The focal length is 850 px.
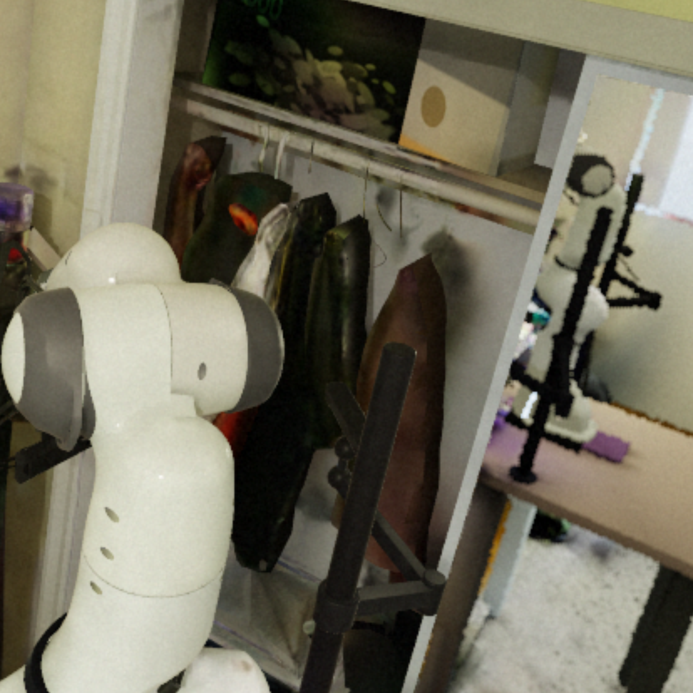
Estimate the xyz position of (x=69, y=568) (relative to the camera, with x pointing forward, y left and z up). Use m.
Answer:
(1.991, 0.635, -0.495)

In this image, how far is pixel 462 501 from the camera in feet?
4.94

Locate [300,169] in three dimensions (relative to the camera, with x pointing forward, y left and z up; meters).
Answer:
(2.251, 0.127, 0.483)

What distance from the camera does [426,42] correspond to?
168.1 centimetres

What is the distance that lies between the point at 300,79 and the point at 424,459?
2.843ft

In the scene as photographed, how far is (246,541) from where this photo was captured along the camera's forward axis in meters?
1.90

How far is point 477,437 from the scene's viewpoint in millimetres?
1459

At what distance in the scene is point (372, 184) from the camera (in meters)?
2.17

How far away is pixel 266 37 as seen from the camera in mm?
1844

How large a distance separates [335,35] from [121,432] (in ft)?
4.50

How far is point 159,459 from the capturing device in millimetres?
598

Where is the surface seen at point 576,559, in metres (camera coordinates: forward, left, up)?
(1.437, -0.373, -0.340)

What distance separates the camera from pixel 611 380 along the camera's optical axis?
132.4 cm

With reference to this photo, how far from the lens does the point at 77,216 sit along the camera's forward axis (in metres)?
1.70

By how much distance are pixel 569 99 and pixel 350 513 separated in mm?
1311
